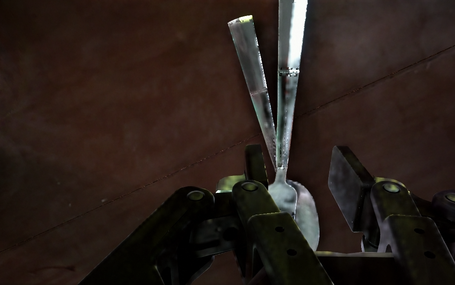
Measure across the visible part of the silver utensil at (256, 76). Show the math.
True size ≈ 7.8 cm
Edges: (239, 17), (276, 141)
Size in pixels = √((276 - 239)² + (141 - 17)²) = 129 px
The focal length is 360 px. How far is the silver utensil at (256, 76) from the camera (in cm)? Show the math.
Distance from the camera = focal length · true size / size in pixels = 360 · 7.8 / 129 = 21.8 cm
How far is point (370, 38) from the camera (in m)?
0.22
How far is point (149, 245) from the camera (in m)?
0.09
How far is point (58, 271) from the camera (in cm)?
26.4
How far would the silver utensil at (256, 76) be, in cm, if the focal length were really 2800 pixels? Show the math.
Distance from the camera = focal length · true size / size in pixels = 2800 · 7.8 / 129 = 169.3 cm
